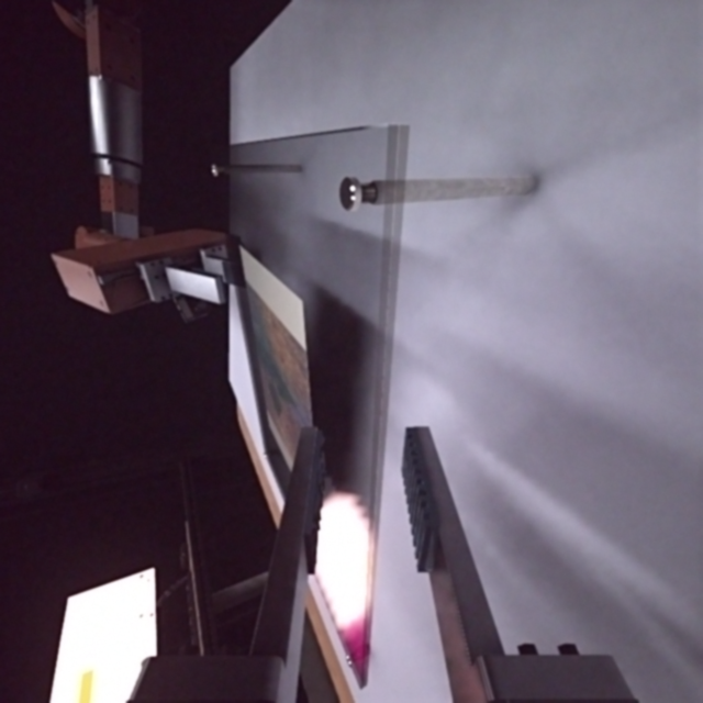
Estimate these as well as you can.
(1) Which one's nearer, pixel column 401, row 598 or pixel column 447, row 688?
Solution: pixel column 447, row 688
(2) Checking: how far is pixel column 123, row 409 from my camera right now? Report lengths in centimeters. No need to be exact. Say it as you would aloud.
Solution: one hundred thirty-four centimetres
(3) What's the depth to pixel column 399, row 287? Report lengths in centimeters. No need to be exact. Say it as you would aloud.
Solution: eighteen centimetres
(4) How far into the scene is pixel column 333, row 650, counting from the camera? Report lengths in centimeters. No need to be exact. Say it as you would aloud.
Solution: thirty-five centimetres
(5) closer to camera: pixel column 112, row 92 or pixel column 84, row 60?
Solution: pixel column 112, row 92
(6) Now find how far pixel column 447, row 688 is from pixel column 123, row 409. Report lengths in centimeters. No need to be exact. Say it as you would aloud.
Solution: one hundred fifty-two centimetres
